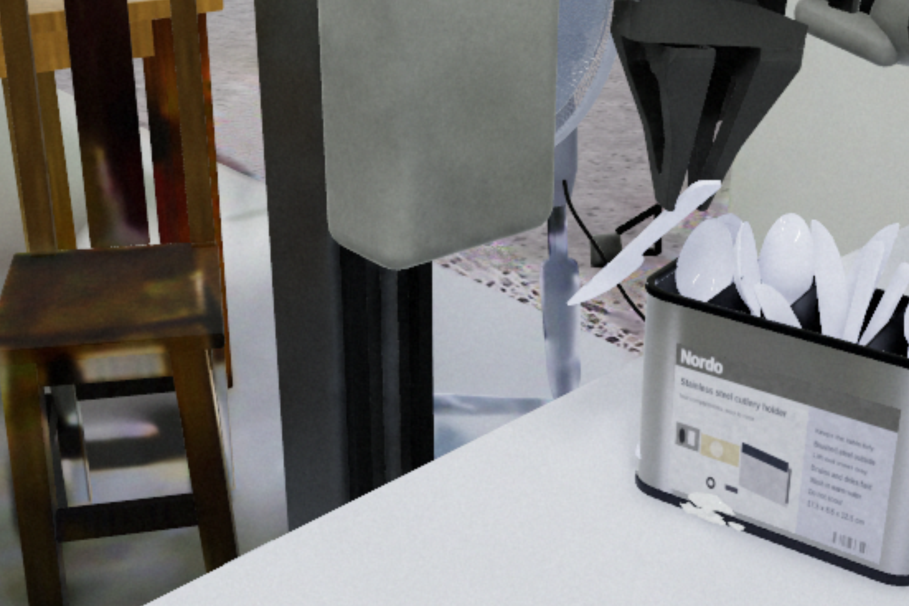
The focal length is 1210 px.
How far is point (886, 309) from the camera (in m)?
0.68
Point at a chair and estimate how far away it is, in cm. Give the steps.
Location: (94, 347)
Endpoints: (5, 283), (219, 268)
Apparent size = √((219 − 5)² + (283 − 268)²) = 215 px
True size ≈ 28.9 cm
Distance from the camera = focal length × true size ÷ apparent size = 1210 × 28.9 ÷ 215 = 162.6 cm
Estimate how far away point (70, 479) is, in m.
1.93
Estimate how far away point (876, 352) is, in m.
0.61
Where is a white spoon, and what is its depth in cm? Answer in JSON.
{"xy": [743, 266], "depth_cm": 71.4}
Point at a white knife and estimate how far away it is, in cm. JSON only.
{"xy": [614, 271], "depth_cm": 57.9}
